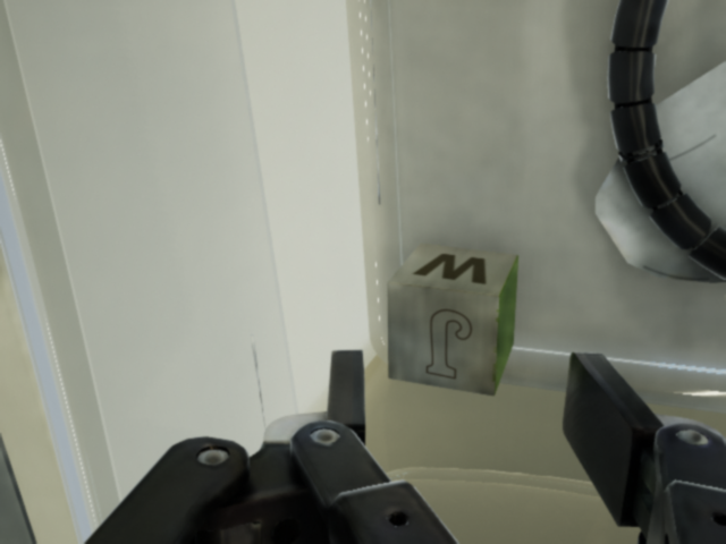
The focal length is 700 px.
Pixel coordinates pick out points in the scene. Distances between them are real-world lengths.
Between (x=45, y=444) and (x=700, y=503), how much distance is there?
131 mm

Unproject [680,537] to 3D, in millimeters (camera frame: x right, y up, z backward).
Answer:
(41, -34, -91)

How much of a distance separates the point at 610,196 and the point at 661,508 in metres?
0.097

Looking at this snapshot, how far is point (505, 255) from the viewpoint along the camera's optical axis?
200 millimetres

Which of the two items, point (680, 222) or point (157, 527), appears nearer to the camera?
point (157, 527)

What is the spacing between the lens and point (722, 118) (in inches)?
6.53

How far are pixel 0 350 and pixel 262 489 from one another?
7.2 centimetres

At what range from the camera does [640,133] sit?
167 millimetres

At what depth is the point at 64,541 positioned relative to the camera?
0.548ft

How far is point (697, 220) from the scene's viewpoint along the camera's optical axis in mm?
172

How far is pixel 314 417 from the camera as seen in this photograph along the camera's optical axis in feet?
0.453

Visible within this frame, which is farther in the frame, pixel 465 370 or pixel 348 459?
pixel 465 370

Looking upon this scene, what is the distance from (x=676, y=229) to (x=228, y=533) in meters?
0.127

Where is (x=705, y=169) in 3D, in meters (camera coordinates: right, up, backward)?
(0.084, 0.025, -0.173)

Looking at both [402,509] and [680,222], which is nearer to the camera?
[402,509]

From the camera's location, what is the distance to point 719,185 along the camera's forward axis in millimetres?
173

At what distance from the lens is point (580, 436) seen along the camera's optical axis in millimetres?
157
